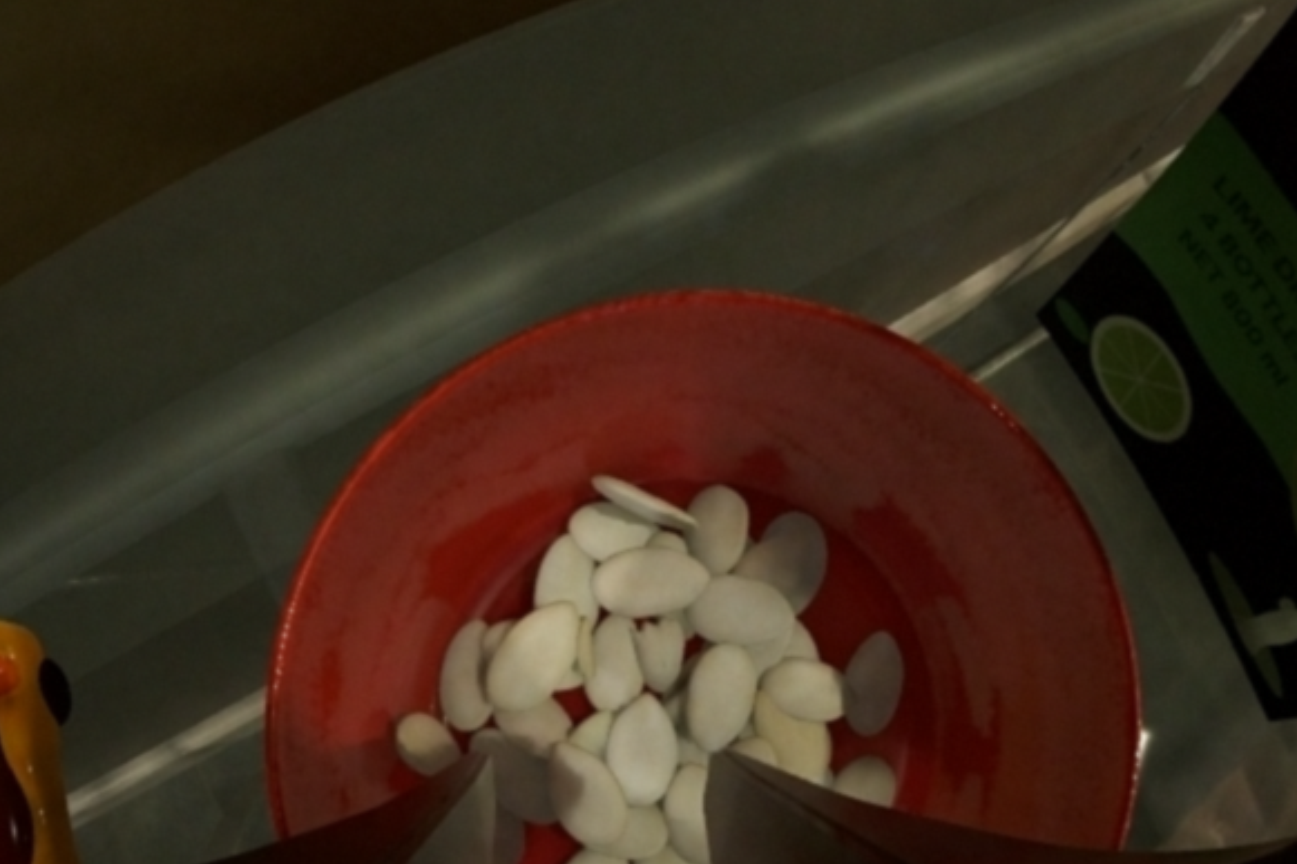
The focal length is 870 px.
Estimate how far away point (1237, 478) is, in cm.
13.2
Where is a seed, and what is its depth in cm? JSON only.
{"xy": [583, 786], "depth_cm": 13.5}
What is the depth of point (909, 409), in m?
0.125
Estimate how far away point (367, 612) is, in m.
0.122
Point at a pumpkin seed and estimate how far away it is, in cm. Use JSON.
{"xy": [719, 679], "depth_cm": 14.1}
